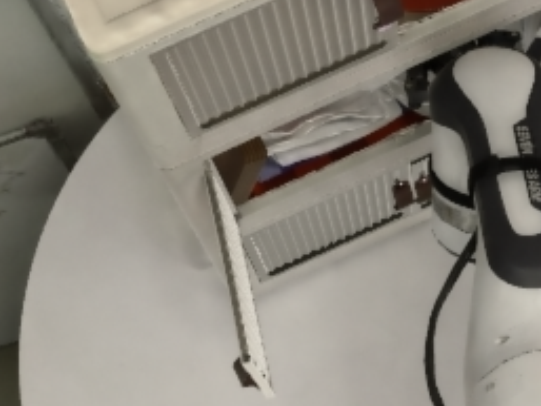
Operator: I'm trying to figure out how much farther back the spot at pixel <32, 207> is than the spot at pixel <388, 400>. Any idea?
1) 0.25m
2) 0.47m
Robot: 2)
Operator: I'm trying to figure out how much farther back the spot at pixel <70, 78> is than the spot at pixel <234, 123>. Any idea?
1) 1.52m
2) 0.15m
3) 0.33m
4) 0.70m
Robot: 4)
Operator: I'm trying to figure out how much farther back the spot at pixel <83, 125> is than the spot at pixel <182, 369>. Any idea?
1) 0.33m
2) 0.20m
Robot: 1)
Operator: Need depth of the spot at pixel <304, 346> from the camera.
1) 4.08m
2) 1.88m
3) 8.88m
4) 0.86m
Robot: 2)
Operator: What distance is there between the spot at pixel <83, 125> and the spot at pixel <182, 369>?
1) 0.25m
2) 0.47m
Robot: 2)
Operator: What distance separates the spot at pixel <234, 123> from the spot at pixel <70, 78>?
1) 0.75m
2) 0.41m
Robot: 1)
